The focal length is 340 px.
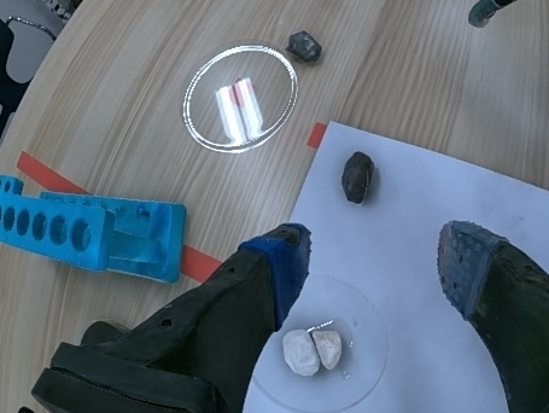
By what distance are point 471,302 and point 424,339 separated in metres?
0.12

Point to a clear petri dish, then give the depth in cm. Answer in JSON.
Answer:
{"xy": [218, 104], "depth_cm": 26.0}

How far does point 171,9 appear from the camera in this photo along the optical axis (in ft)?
1.02

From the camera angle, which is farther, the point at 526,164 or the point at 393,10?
the point at 393,10

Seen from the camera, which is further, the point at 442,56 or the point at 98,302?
the point at 98,302

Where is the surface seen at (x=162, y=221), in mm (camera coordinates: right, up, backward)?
(-80, -12, -236)

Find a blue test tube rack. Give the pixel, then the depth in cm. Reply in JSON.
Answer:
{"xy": [112, 224], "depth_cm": 18.6}

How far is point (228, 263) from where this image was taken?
8.6cm

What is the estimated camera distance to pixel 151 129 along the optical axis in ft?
0.91

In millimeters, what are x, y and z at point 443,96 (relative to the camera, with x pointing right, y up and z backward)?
(121, 80, -219)

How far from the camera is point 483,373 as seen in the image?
0.566ft

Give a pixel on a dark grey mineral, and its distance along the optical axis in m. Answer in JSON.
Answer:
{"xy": [299, 48], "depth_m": 0.243}

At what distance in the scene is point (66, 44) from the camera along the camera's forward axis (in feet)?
1.15

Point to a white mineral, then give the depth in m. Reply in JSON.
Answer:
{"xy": [303, 345], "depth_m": 0.189}

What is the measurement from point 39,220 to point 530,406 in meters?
0.27

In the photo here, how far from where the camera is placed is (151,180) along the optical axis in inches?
10.47

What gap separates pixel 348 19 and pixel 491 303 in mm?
254

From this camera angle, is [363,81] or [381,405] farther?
[363,81]

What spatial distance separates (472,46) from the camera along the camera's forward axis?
0.723ft

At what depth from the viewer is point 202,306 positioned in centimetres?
6.4

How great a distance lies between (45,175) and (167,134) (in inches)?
6.24
